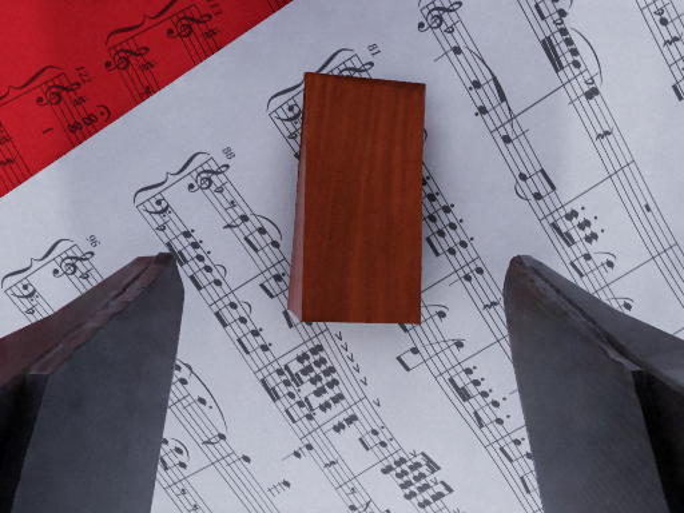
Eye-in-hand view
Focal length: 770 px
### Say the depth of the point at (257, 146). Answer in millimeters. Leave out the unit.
190

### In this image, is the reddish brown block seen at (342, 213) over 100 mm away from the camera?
yes

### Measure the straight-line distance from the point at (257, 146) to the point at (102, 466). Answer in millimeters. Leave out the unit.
101

